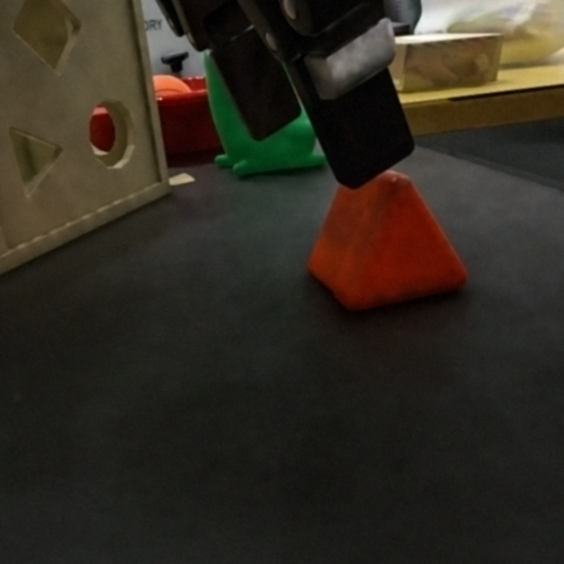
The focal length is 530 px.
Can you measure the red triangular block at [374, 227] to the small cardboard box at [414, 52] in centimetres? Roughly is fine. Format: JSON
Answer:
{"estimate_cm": 37}
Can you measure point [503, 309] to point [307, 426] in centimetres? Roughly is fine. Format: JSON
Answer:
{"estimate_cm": 9}
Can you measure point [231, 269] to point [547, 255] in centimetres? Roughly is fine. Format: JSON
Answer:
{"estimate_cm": 13}
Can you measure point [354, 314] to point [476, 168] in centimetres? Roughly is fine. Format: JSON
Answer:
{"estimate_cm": 21}
